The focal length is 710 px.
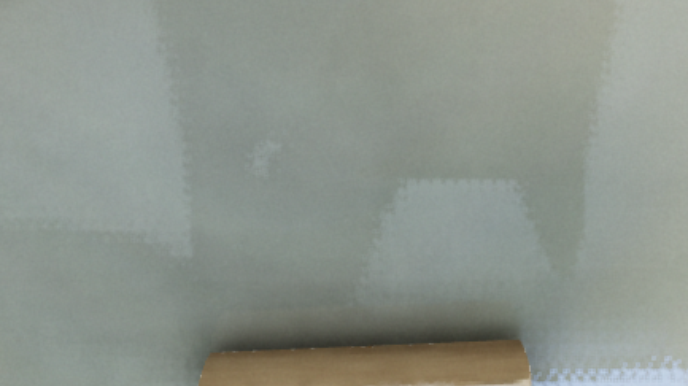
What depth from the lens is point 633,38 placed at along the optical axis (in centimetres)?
10.0

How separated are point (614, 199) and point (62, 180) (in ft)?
0.290

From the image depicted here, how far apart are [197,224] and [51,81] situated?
30mm

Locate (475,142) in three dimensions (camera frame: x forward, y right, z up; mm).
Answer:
(109, 20, 8)

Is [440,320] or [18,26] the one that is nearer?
[18,26]

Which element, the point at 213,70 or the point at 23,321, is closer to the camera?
the point at 213,70

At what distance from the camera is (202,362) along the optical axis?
5.25 inches

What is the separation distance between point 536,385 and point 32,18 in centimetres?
10.5

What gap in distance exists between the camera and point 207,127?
0.361 ft

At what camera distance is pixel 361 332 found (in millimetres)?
128

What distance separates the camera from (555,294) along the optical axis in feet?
0.402

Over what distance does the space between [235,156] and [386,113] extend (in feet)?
0.080

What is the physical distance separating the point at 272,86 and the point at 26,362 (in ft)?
0.242

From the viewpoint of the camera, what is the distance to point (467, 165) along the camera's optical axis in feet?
0.365

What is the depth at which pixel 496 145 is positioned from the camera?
0.109 meters

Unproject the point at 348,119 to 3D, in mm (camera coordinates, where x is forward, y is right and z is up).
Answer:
(108, 1, 11)

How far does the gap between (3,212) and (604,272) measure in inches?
3.96

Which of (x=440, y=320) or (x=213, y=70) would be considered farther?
(x=440, y=320)

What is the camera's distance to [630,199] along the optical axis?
11.3 cm

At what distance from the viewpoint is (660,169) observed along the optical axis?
0.360 ft

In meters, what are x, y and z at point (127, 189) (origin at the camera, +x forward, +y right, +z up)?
(0.116, -0.034, 0.000)
